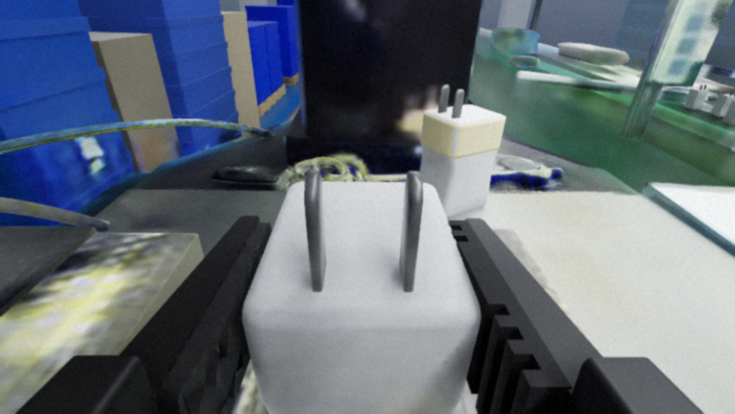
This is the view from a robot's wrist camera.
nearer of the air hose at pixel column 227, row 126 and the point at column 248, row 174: point at column 248, row 174
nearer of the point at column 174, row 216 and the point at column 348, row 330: point at column 348, row 330
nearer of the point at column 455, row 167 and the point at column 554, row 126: point at column 455, row 167
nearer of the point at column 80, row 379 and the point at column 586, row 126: point at column 80, row 379
